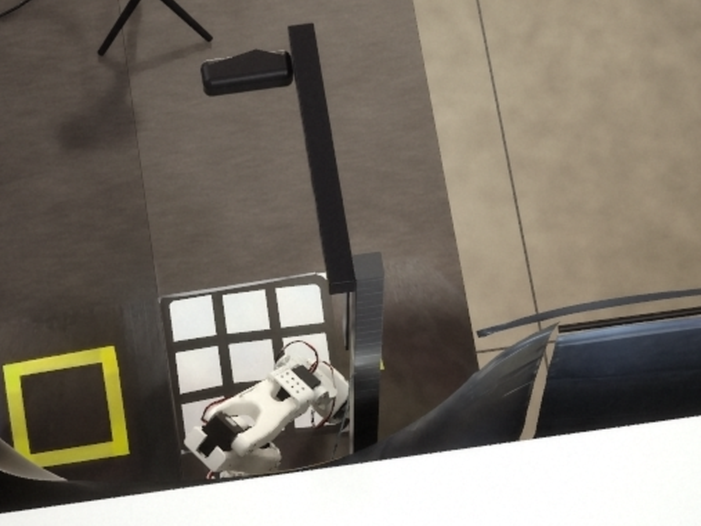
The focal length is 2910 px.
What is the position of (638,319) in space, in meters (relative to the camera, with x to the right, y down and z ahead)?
(0.281, 0.055, 2.845)

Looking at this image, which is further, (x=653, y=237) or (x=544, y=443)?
(x=653, y=237)

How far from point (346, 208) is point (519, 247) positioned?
32.68 inches

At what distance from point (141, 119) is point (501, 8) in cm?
104.3

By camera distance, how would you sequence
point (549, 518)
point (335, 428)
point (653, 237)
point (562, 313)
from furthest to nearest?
1. point (653, 237)
2. point (335, 428)
3. point (562, 313)
4. point (549, 518)

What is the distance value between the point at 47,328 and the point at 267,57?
75.3cm

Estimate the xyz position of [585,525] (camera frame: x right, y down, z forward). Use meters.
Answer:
(0.212, 0.236, 2.624)

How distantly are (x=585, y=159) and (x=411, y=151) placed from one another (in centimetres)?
86.2

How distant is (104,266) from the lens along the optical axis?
343.0 centimetres

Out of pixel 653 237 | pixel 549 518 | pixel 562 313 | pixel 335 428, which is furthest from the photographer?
pixel 653 237

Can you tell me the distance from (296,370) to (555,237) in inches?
44.75

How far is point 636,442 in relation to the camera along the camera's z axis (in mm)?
2656

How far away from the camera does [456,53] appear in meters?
4.378

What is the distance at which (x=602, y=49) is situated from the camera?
172.52 inches

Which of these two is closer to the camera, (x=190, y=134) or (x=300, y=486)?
(x=300, y=486)

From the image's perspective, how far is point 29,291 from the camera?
134.52 inches

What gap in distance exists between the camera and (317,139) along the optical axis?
8.864 feet

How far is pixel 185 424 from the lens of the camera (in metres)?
3.352

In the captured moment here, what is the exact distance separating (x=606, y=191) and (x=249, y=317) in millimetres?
1026

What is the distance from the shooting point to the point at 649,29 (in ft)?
14.421

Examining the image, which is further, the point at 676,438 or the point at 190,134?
the point at 190,134

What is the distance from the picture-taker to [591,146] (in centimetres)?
431.8

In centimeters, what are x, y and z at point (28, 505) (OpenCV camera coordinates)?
(-32.5, 24.4, 292.6)
